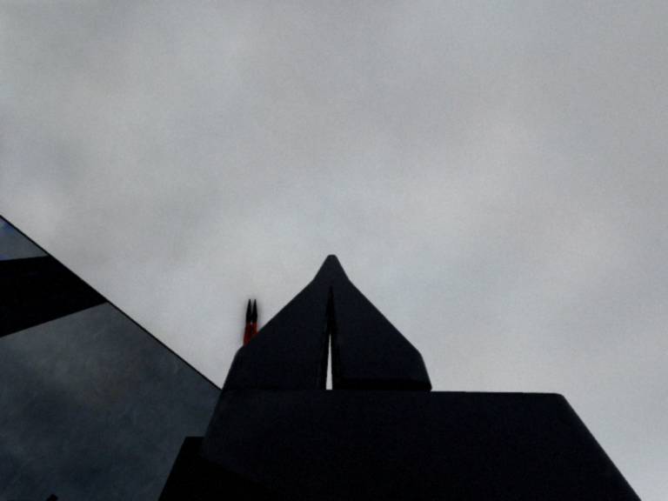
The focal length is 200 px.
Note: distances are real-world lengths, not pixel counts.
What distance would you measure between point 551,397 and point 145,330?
1.189 feet

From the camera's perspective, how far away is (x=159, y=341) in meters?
0.26

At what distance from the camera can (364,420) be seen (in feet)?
0.12

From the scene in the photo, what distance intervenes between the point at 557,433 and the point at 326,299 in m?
0.06

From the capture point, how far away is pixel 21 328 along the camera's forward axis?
0.40m

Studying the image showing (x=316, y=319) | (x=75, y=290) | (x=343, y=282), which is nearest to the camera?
(x=316, y=319)

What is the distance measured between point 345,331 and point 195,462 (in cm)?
6.7

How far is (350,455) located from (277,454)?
0.041ft

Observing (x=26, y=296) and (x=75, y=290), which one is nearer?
(x=26, y=296)

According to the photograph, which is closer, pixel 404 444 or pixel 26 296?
pixel 404 444

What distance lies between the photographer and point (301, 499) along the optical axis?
0.104 feet

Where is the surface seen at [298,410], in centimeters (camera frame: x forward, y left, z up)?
(3.8, 0.7, -3.0)

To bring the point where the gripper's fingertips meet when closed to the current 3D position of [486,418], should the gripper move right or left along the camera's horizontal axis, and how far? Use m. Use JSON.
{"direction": "right", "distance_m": 0.030}

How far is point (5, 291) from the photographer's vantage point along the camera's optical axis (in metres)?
0.35

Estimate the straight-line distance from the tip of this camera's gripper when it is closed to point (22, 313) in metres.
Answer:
0.65

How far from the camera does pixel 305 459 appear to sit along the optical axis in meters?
0.03

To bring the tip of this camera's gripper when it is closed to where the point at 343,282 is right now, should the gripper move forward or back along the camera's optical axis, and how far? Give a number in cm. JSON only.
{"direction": "back", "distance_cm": 3.9}

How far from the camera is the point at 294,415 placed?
1.46 inches

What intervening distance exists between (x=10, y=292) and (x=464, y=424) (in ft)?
2.17

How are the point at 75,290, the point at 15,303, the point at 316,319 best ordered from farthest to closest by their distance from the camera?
the point at 75,290 → the point at 15,303 → the point at 316,319

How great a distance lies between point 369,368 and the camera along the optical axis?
0.139 ft

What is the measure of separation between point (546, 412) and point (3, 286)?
0.71 m

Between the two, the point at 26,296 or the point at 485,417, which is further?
the point at 26,296

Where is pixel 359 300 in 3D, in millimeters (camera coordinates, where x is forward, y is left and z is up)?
(67, -9, -17)

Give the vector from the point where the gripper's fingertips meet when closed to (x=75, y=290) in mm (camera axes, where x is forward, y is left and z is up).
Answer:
(321, 562, -81)

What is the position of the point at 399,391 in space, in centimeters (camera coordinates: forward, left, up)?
(3.9, -1.3, -2.8)

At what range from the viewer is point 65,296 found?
429 mm
